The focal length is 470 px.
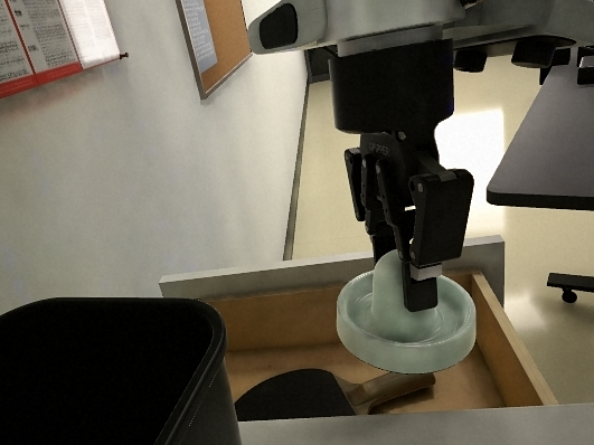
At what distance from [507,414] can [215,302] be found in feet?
1.307

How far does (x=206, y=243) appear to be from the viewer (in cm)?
100.0

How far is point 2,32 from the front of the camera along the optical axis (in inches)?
16.81

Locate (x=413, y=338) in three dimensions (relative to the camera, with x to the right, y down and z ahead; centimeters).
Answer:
(8.1, 8.3, 34.0)

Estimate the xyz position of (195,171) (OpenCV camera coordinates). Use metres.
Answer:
(-0.222, -0.109, 0.991)

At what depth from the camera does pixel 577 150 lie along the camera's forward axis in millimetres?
724

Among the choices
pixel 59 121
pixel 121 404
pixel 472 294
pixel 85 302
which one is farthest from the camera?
pixel 472 294

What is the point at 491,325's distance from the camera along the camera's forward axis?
0.533m

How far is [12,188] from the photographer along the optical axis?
42.4cm

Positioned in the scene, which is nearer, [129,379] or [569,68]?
[129,379]

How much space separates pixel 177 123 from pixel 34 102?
17.77 inches

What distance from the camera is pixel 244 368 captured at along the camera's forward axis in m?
0.631

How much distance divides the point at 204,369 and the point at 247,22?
2.055 m

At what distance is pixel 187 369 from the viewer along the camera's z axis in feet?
0.669

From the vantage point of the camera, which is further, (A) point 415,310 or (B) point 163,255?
(B) point 163,255

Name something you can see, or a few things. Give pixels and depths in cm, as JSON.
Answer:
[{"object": "citrus juicer", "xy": [364, 308], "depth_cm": 37.6}]

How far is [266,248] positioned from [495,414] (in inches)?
55.45

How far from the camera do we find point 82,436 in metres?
0.236
